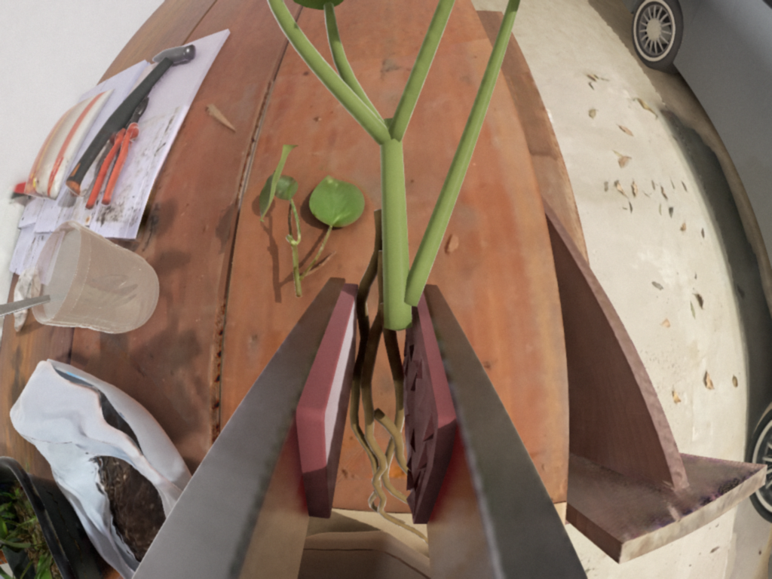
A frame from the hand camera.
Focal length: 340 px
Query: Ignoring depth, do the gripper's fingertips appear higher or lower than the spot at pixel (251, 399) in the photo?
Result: In the photo, the gripper's fingertips appear higher than the spot at pixel (251, 399).
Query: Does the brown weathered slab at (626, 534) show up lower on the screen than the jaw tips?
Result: Yes.
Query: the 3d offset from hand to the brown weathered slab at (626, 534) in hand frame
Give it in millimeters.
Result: That's 194 mm to the right, 208 mm down and 27 mm forward.
